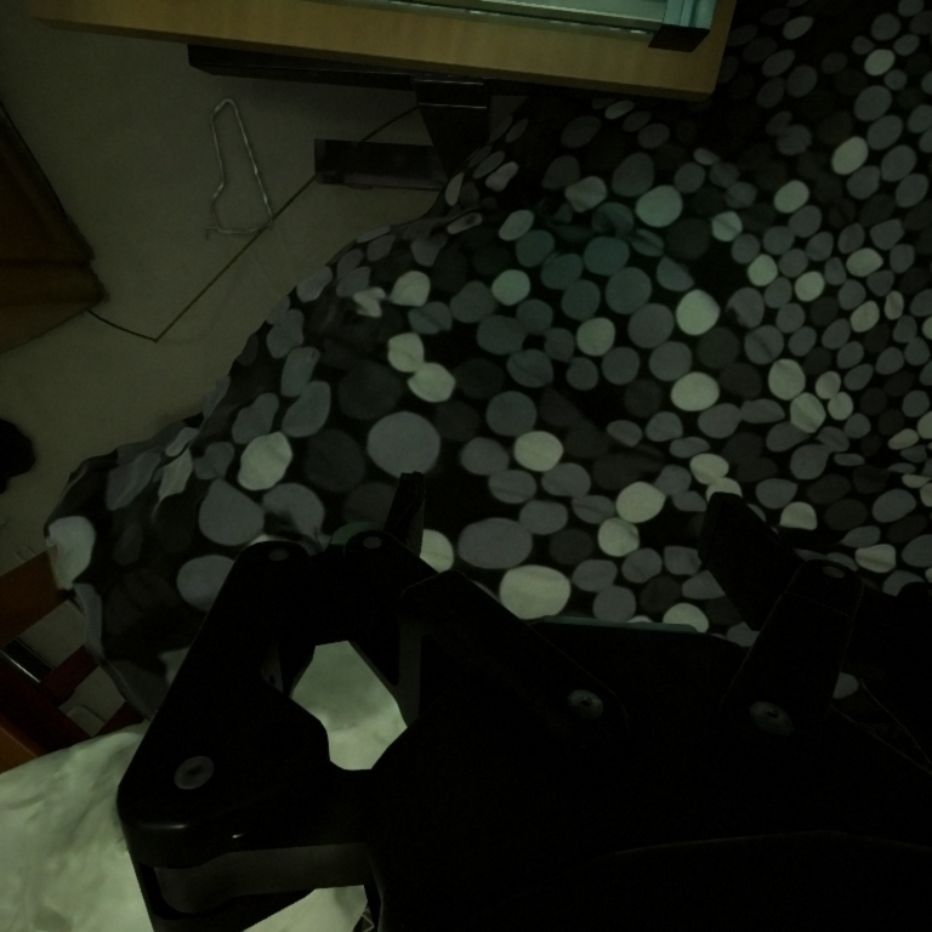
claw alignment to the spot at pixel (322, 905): left by 5 in, down by 14 in
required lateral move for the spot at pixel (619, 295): right
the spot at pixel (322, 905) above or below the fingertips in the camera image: below
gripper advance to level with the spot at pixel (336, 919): 2 in
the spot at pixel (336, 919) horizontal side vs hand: left
